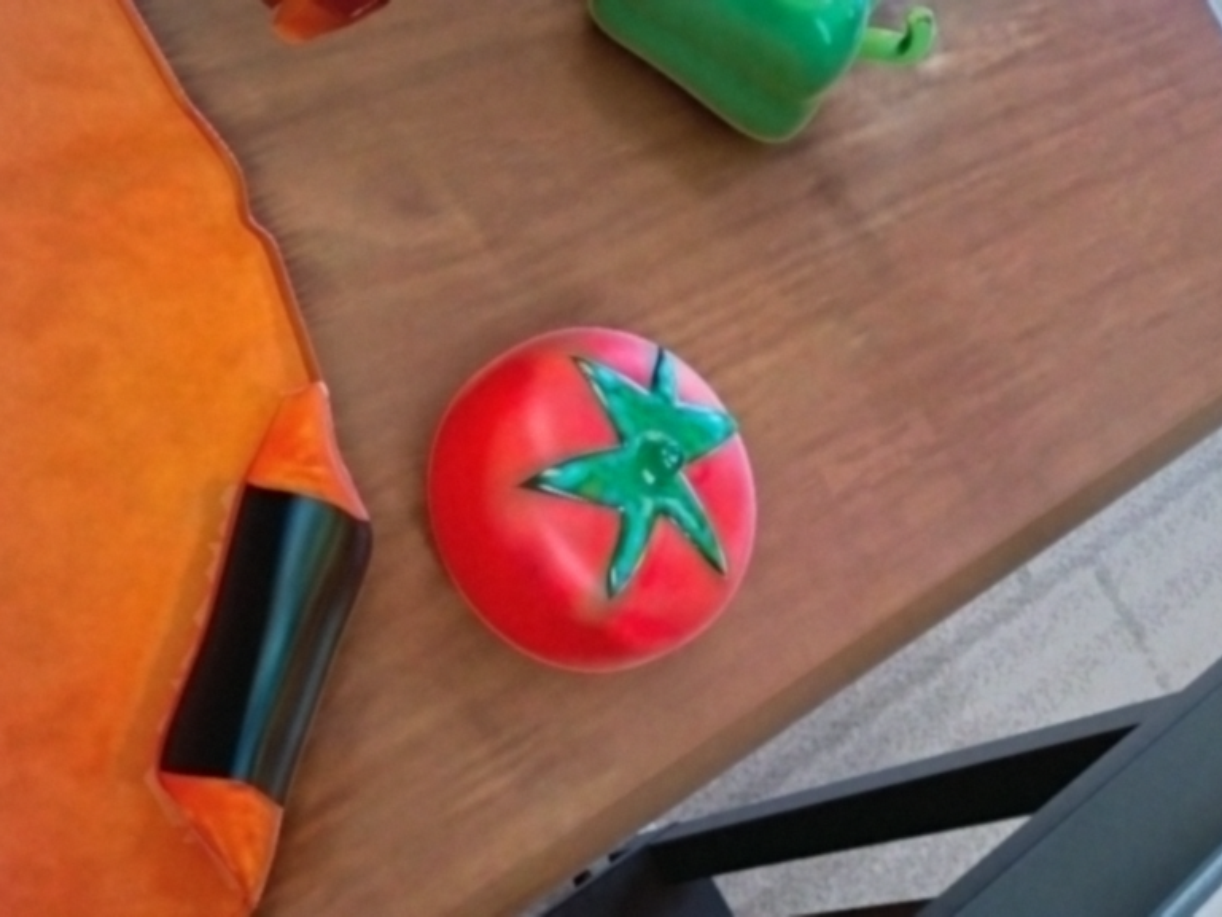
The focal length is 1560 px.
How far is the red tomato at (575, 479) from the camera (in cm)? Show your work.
Real size ~ 5.7 cm
Opposite edges: (486, 366), (697, 633)
Size in the image = sqrt((697 - 486)**2 + (633 - 366)**2) = 340 px
Distance from the camera = focal length * real size / size in the image = 1560 * 5.7 / 340 = 26.2 cm
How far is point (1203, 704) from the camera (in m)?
0.458
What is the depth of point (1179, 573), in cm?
143.7
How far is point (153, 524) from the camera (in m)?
0.258
